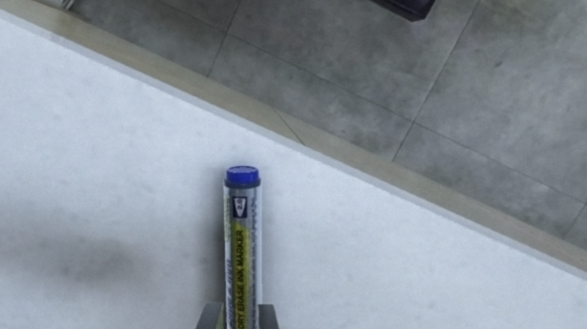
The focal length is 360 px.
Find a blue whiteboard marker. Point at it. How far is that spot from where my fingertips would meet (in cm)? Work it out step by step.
Where the fingertips would meet: at (238, 328), depth ~ 14.1 cm
Blue whiteboard marker: at (246, 190), depth ~ 17.0 cm
Ahead = object depth - fingertip depth = 17.0 - 14.1 = 2.9 cm
Right of the fingertips ~ 0.3 cm
Down from the fingertips ~ -5.1 cm
Total distance = sqrt(ahead**2 + right**2 + down**2) = sqrt(2.9**2 + 0.3**2 + (-5.1)**2) = 5.9 cm
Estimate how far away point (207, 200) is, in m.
0.191
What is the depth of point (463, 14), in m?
0.985
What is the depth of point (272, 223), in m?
0.193
